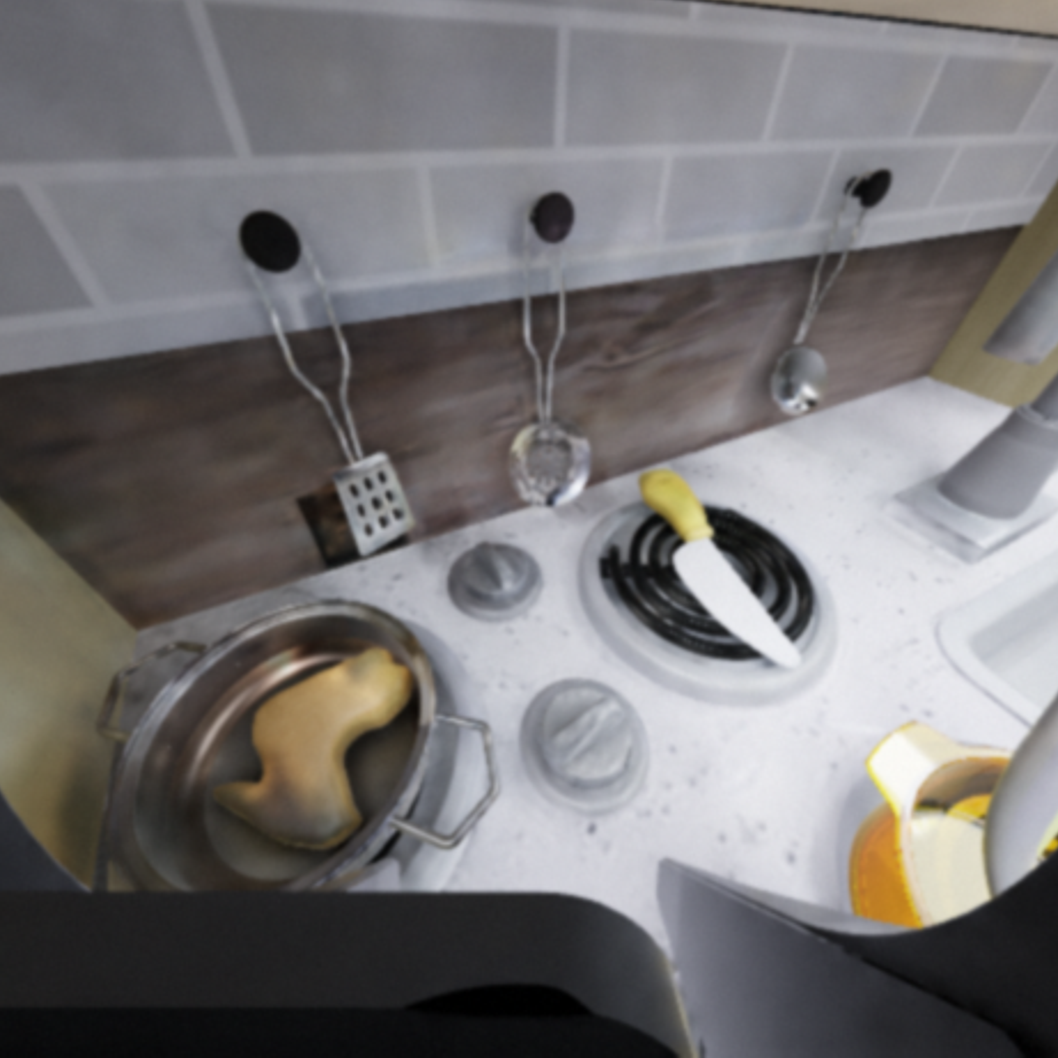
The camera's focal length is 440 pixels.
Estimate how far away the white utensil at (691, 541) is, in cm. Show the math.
Real size ≈ 11.9 cm
Edges: (646, 473), (768, 658)
Size in pixels = √((768 - 646)² + (658 - 473)²) = 222 px
Depth = focal length × real size / size in pixels = 440 × 11.9 / 222 = 23.6 cm
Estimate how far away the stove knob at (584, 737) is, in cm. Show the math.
Real size ≈ 3.6 cm
Edges: (539, 737), (631, 737)
Size in pixels = 631 - 539 = 92 px
Depth = focal length × real size / size in pixels = 440 × 3.6 / 92 = 17.2 cm
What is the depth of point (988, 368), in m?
0.399
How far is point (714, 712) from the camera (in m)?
0.193
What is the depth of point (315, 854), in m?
0.140
